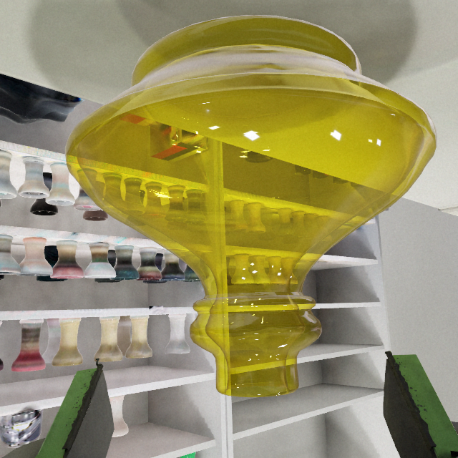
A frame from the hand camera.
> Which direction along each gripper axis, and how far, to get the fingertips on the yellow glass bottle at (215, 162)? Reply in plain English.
Should be 0.4 inches to the left, 2.6 inches up and 0.2 inches forward.
